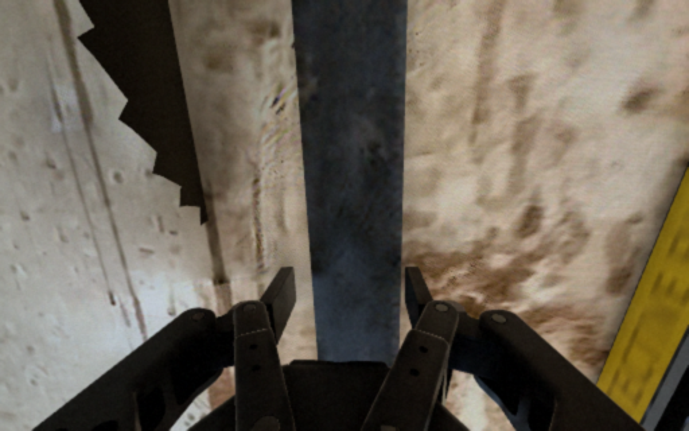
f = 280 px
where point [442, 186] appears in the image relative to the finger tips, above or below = Above.
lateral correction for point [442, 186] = Right.
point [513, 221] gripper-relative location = 3 in right, then 1 in up, then 0 in forward.
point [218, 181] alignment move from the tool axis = 3 in left, then 2 in up.
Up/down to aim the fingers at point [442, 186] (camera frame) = Up.
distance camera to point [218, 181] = 6 in.
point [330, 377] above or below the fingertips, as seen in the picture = Below.
